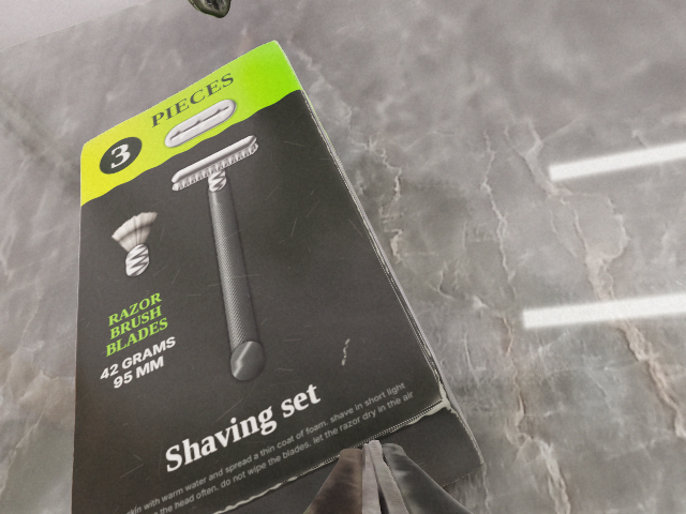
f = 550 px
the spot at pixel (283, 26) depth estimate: 35 cm
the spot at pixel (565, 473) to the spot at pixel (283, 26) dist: 30 cm
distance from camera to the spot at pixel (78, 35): 46 cm
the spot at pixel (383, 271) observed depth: 15 cm
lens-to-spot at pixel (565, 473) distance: 15 cm
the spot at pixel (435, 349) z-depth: 19 cm
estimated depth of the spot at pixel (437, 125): 25 cm
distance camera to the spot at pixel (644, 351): 17 cm
